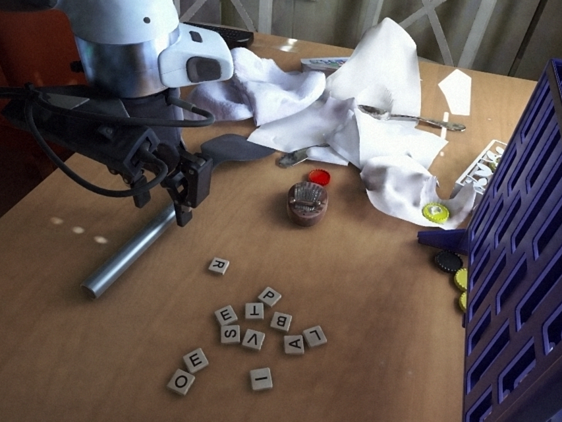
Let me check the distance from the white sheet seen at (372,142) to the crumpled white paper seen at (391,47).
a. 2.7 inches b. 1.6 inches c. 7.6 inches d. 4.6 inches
c
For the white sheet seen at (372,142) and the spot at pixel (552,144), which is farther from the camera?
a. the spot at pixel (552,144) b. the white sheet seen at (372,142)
b
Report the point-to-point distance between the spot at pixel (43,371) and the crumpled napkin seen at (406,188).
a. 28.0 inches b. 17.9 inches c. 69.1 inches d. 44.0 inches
b
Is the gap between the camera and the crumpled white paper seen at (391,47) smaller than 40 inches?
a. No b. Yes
b
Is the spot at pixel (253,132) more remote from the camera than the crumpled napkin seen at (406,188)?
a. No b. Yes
b
